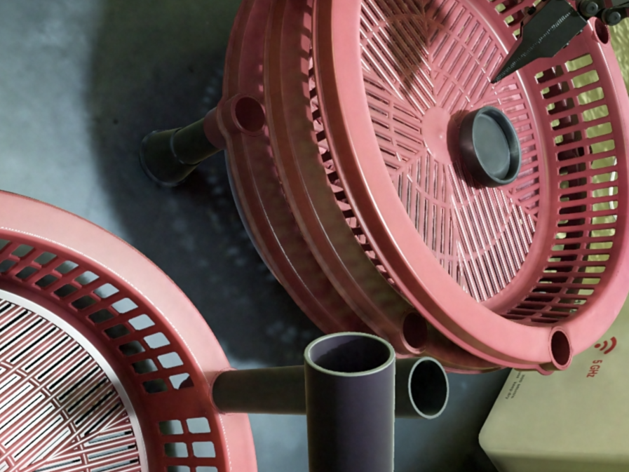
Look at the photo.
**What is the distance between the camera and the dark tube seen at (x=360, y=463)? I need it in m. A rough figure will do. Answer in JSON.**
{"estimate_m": 0.19}

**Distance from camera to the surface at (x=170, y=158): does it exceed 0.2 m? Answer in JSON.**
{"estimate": true}

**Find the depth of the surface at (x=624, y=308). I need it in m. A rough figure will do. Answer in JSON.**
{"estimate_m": 0.65}

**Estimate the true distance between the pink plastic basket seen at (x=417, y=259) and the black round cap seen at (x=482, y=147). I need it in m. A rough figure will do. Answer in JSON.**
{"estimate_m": 0.17}

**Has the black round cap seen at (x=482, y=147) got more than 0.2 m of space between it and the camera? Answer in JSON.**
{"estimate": true}

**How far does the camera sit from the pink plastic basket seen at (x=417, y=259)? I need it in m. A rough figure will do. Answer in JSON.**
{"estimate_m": 0.35}

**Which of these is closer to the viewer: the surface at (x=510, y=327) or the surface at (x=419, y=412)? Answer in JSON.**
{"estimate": "surface at (x=419, y=412)"}

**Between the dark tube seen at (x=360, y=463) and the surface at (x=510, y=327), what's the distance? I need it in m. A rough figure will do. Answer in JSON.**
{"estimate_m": 0.22}

